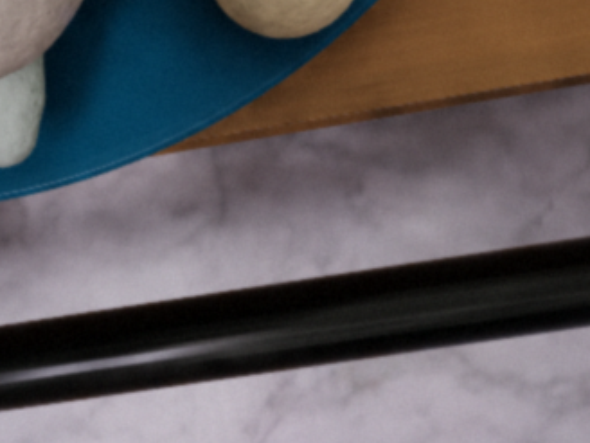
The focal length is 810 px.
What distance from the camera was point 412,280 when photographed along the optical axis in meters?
0.198

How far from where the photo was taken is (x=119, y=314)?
0.657 ft

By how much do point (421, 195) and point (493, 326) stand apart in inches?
3.93

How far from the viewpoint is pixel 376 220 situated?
0.292 meters

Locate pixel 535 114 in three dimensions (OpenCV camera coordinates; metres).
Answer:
(0.083, -0.038, 0.290)

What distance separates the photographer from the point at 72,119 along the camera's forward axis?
0.470ft

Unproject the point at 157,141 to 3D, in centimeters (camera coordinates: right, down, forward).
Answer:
(-2.4, -1.4, 14.1)

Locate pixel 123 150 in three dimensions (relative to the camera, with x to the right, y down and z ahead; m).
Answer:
(-0.031, -0.013, 0.141)

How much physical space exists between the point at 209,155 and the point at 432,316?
0.121m

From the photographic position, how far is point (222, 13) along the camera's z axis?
5.67 inches

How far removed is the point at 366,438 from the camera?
0.299 m

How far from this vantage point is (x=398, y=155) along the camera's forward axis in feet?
0.951

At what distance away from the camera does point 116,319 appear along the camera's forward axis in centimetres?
19.9

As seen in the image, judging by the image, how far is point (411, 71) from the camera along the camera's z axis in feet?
0.528

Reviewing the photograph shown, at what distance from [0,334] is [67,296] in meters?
0.093
